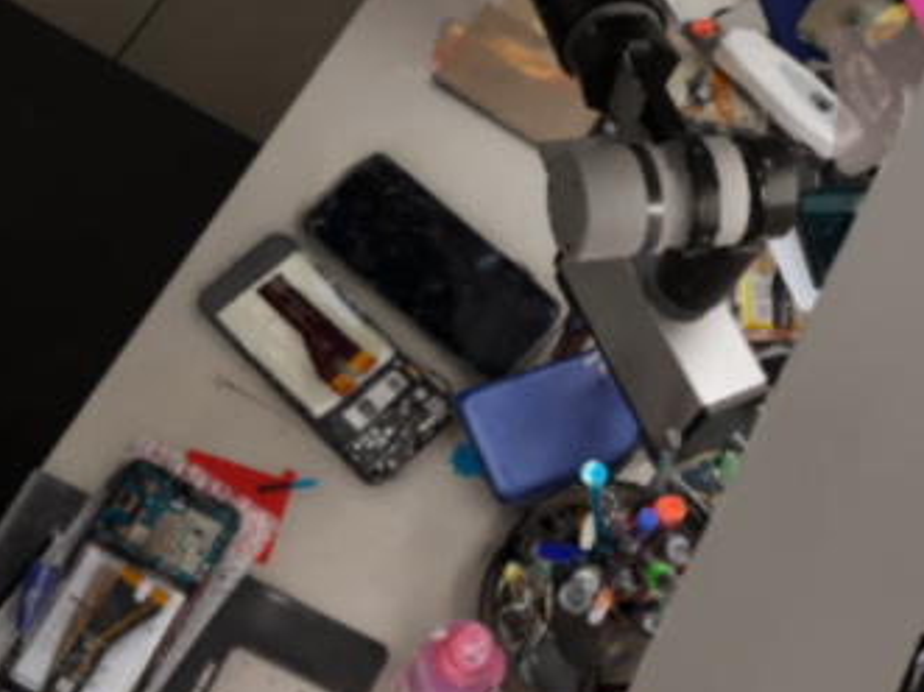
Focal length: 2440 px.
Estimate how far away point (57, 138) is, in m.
2.378
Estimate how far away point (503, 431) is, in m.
1.465
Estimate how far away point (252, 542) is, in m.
1.417
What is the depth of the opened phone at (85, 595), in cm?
135.4
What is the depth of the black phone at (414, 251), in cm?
153.3
